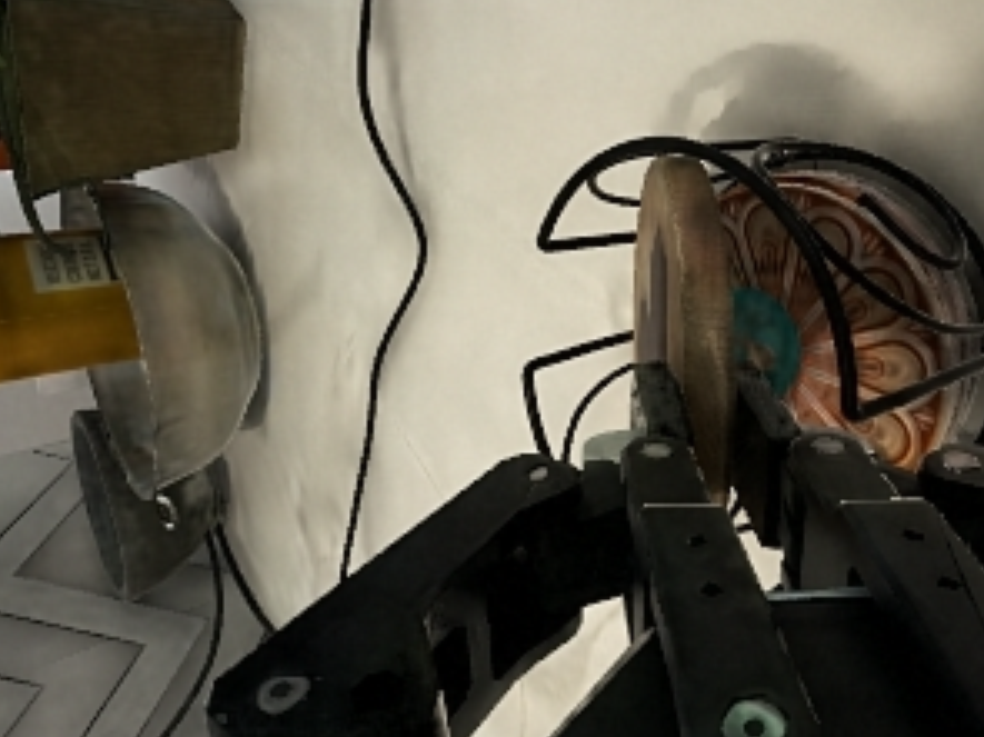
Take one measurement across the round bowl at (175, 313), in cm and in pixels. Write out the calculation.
Physical size ≈ 22.2 cm
Edges: (169, 482), (179, 203)
Size in pixels = sqrt((179 - 169)^2 + (482 - 203)^2) = 279 px
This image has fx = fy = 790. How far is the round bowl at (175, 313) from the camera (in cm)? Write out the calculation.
Depth = focal length * physical size / size in pixels = 790 * 22.2 / 279 = 62.9 cm
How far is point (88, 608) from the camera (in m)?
0.826
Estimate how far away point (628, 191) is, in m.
0.309
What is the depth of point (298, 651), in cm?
8.4
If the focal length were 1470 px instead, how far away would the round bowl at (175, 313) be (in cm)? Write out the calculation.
Depth = focal length * physical size / size in pixels = 1470 * 22.2 / 279 = 117.0 cm
